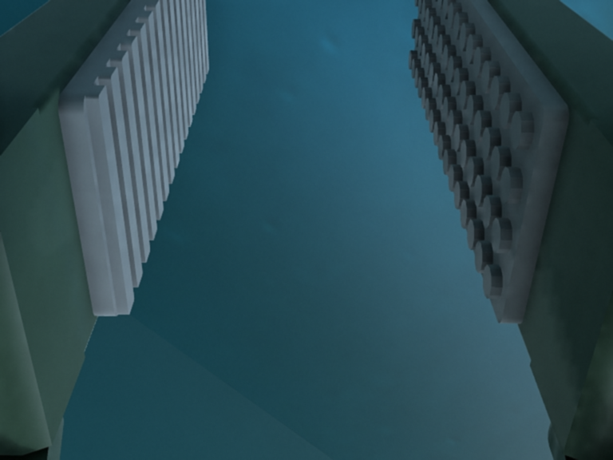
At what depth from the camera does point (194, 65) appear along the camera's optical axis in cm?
10.7

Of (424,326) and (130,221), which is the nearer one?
(130,221)

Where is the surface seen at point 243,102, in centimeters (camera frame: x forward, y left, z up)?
(17.0, 1.5, 3.0)

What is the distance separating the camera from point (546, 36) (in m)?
0.07

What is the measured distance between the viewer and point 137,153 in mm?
70

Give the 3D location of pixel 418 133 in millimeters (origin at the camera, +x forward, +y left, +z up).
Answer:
(181, -28, 24)

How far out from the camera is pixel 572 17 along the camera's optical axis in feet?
0.24

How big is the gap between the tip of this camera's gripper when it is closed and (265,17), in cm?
4.5

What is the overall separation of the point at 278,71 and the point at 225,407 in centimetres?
10.8

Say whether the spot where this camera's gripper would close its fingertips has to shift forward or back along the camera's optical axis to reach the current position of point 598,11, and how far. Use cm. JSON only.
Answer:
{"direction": "forward", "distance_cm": 5.3}

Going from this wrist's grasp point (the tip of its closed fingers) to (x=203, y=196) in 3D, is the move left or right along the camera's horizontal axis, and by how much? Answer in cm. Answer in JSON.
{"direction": "left", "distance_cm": 2.6}

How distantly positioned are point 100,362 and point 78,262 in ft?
0.50

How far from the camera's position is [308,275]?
20.0 centimetres

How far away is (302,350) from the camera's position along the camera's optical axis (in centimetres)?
21.5

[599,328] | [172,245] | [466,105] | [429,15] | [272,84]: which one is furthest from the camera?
[172,245]

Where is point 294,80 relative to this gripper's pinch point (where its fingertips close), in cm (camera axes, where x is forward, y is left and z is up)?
(5.2, 0.3, -0.1)

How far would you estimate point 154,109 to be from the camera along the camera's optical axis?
80 mm

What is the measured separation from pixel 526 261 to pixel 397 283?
0.14 metres

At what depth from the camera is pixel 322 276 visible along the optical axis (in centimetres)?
20.1

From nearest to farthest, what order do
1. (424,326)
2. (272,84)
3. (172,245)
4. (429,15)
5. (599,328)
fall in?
(599,328) < (429,15) < (272,84) < (172,245) < (424,326)

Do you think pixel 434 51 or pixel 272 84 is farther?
pixel 272 84

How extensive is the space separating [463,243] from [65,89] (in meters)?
0.16

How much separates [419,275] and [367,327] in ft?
0.07

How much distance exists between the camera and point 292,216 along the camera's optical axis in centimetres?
18.9

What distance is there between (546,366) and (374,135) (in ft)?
0.41

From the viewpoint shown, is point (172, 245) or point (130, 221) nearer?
point (130, 221)

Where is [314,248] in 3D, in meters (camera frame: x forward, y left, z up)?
(0.195, -0.002, -0.005)
